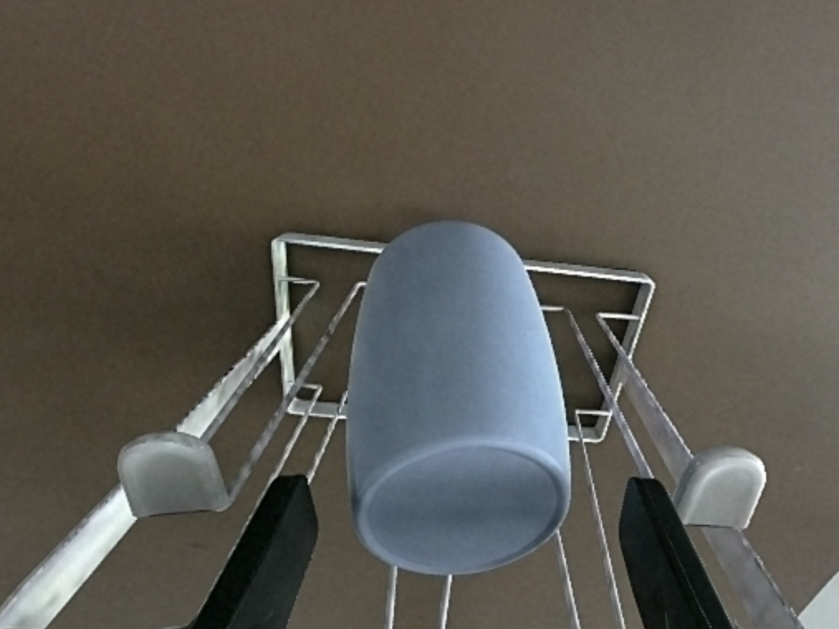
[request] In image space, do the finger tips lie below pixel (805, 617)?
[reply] No.
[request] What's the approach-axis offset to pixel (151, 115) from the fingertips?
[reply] 6.0 inches.
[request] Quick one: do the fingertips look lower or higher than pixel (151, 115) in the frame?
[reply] Lower.
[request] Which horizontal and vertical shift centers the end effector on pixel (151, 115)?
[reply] 6.9 inches to the left, then 3.3 inches up.
